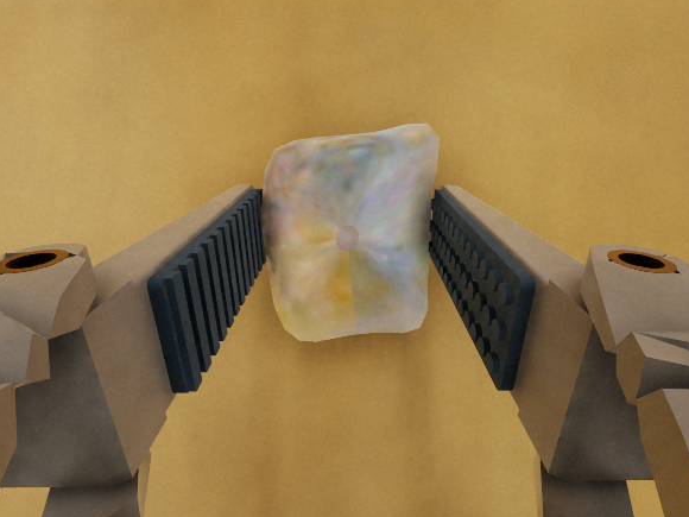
**How far is it from the small packet at (x=340, y=263) over to pixel (x=471, y=13)?**
0.121 m.

**How far into the scene is the small packet at (x=340, y=263), counting from the camera?**
0.096 m.

**How much distance separates the camera from pixel (x=453, y=265)?**
0.075 m.

**What's the 3D distance pixel (x=278, y=284) to pixel (x=453, y=265)?**
0.047 m.

**Which of pixel (x=346, y=108) and pixel (x=482, y=207) is at the front, depth-wise?**
Pixel (x=482, y=207).

**Compute the depth of pixel (x=412, y=492) in camera coordinates.**
0.134 m.

**distance from camera to pixel (x=151, y=490)?**
0.138 m.

